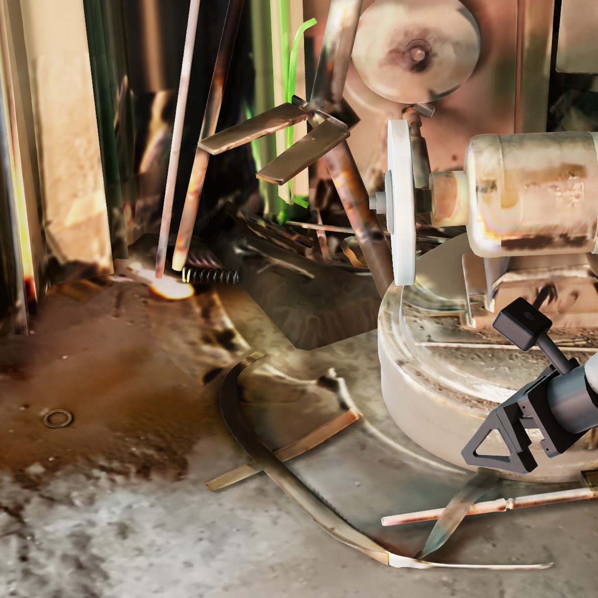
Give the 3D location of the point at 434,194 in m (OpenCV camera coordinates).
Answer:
(0.165, -0.127, 2.966)

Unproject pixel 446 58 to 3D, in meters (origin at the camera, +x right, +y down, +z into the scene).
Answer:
(0.197, -0.322, 3.246)

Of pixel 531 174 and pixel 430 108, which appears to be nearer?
pixel 531 174

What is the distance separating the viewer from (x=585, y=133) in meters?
2.974

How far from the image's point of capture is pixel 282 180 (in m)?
3.037

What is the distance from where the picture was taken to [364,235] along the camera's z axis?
319.6cm

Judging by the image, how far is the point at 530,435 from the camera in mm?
2931

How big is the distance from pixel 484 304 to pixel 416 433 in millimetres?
182

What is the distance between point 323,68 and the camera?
122.08 inches

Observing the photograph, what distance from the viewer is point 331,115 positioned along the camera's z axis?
3.122 meters

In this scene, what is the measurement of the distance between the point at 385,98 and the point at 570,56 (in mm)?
256

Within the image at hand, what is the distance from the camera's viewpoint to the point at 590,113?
3310 mm

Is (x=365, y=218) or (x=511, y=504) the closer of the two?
(x=511, y=504)

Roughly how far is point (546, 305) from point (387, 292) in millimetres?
226

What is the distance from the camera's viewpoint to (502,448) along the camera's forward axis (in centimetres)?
295.7

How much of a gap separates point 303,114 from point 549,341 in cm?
94.0
